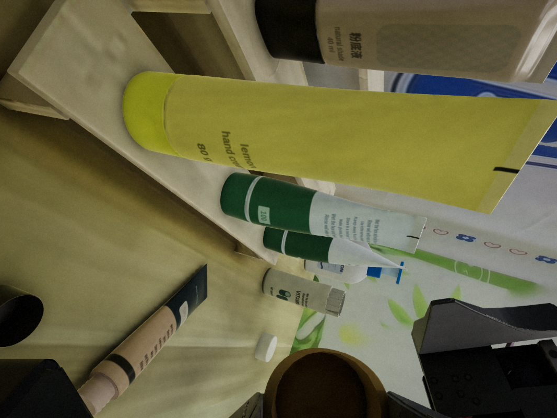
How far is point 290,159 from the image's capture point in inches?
4.92

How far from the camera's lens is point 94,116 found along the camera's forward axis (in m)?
0.13

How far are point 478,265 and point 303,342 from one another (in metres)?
0.40

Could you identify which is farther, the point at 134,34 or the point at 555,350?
the point at 555,350

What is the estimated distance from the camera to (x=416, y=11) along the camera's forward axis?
0.393ft

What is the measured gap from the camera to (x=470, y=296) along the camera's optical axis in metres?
0.66

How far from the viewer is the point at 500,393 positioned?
21.3cm

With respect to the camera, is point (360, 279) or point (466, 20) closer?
point (466, 20)

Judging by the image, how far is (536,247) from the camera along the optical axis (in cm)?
56.2

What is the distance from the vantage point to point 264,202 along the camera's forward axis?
0.708ft

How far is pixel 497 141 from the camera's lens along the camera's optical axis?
98mm

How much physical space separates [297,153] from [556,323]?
0.23 m

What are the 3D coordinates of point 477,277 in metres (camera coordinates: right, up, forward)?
(0.406, -0.140, 0.670)

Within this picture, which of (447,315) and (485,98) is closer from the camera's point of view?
(485,98)

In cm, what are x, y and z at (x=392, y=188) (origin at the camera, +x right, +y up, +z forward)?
(4.5, 0.8, 13.1)

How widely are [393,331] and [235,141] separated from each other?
68.1 cm

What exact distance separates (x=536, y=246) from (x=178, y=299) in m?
0.60
